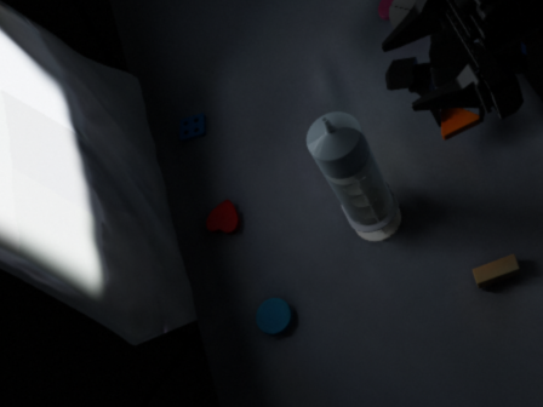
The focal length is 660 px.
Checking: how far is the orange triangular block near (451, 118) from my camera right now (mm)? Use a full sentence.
In camera coordinates, the orange triangular block near (451, 118) has a depth of 934 mm.
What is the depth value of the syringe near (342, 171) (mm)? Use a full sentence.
The distance between the lens and the syringe near (342, 171) is 776 mm.
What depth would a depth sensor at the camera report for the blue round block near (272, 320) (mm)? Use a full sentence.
In camera coordinates, the blue round block near (272, 320) has a depth of 950 mm.
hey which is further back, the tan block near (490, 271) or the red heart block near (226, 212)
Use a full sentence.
Of the tan block near (490, 271) and the red heart block near (226, 212), the one farther from the camera is the red heart block.
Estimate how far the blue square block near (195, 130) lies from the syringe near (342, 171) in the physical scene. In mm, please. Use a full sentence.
From the syringe near (342, 171) to the blue square block near (195, 130) it is 455 mm.
